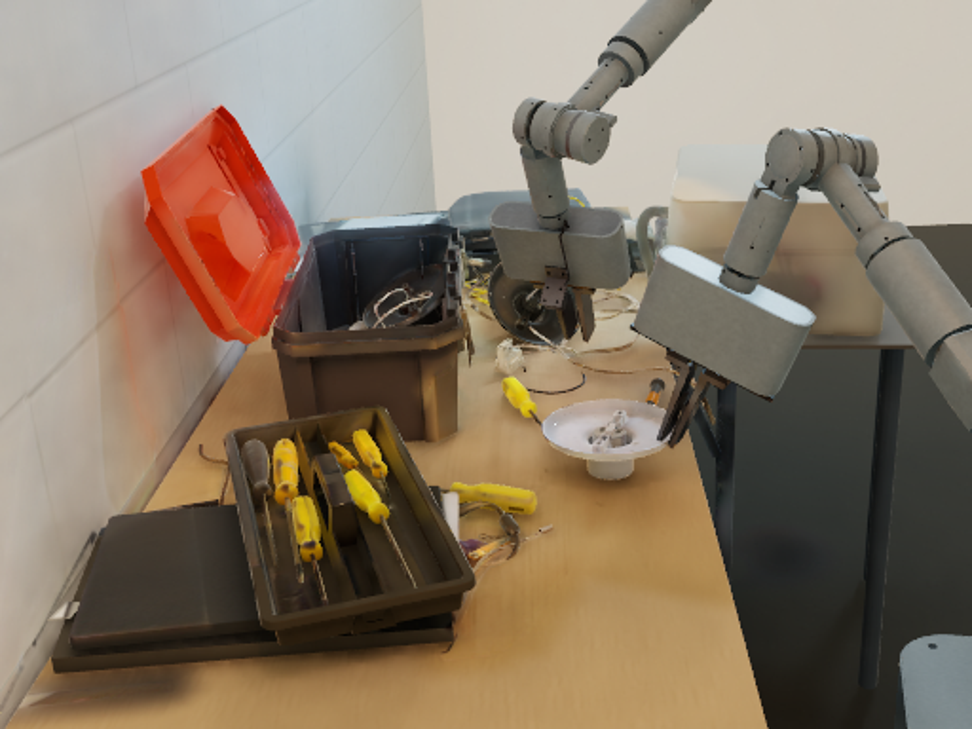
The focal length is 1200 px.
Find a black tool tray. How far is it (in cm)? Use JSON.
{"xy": [348, 547], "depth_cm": 106.5}
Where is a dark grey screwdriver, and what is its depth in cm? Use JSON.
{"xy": [257, 464], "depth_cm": 120.3}
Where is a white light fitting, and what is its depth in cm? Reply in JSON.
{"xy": [631, 429], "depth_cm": 128.0}
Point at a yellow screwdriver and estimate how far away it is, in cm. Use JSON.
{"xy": [308, 524], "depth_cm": 108.4}
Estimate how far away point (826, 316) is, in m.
1.813
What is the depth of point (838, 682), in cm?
210.3
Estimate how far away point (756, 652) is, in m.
2.197
